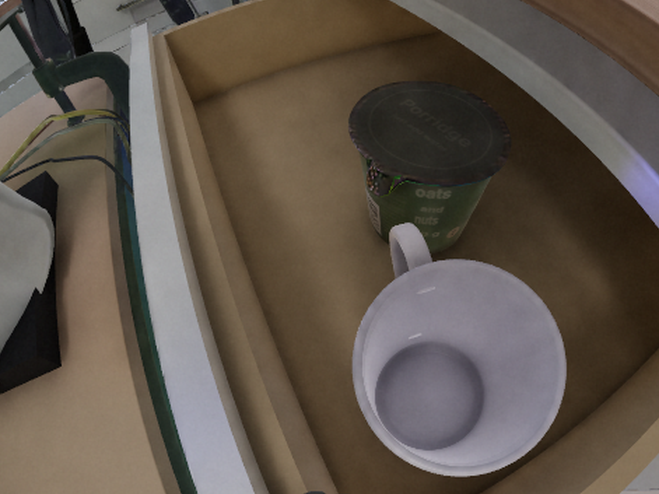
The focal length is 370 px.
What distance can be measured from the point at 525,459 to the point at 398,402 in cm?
8.7

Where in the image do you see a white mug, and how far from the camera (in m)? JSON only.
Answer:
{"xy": [466, 340], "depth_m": 0.185}

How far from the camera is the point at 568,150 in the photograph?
290 millimetres

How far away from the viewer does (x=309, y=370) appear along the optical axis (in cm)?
21.0

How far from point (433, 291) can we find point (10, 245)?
0.781 feet

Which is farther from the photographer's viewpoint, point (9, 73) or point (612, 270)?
point (9, 73)

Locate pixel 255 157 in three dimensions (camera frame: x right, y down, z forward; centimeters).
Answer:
(-6.4, -7.8, 31.1)

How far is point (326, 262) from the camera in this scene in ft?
0.816

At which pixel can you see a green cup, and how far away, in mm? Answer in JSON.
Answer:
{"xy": [403, 132], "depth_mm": 191}

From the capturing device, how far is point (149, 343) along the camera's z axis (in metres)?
0.199

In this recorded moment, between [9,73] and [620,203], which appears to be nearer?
[620,203]

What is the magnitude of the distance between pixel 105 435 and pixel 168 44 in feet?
1.115

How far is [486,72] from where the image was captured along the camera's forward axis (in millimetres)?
361

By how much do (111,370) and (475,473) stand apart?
0.606ft

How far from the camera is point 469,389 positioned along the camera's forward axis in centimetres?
18.8

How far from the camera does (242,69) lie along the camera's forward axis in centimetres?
36.4

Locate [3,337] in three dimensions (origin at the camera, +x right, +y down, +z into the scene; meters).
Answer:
(-0.198, 0.053, 0.157)

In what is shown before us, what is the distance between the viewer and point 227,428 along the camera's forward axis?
0.098m

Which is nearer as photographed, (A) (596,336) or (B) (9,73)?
(A) (596,336)
